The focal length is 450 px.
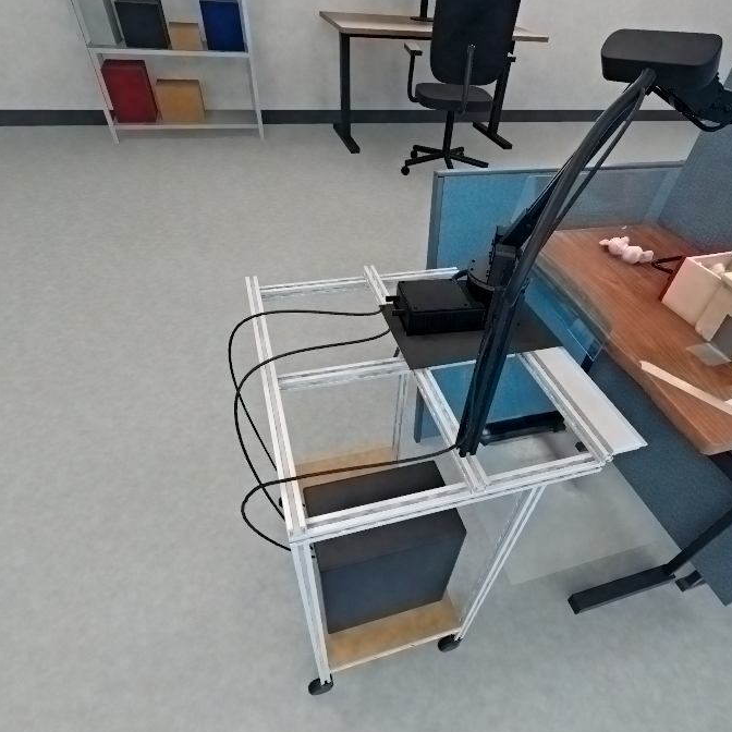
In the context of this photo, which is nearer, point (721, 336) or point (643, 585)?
point (721, 336)

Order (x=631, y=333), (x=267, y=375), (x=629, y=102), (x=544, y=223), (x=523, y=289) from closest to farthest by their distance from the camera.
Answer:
(x=544, y=223), (x=629, y=102), (x=267, y=375), (x=523, y=289), (x=631, y=333)

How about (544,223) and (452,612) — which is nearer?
(544,223)

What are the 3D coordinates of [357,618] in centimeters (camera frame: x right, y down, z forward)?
(-1.6, 49.5, 83.3)

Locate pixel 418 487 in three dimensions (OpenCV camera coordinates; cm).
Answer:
(9.5, 21.7, 77.6)

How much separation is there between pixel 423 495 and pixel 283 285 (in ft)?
1.599

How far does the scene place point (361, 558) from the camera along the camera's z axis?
0.675m

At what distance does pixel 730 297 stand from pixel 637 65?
457mm

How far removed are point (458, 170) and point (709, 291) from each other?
1.853ft

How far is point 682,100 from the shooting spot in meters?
0.478

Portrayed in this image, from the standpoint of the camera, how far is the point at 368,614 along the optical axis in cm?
83.7

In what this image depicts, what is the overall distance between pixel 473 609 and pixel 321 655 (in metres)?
0.295

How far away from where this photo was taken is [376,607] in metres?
0.821

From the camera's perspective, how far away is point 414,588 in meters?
0.811

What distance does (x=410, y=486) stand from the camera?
77.7 centimetres

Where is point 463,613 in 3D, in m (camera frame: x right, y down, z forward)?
(0.199, 0.505, 0.851)

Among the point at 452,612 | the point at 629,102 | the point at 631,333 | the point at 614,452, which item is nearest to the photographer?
the point at 629,102

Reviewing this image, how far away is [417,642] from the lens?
85.1 centimetres

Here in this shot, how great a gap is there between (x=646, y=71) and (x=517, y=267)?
205 millimetres

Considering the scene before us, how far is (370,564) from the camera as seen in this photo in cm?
69.0

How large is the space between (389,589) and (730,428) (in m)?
0.596

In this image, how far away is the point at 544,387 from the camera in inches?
25.03
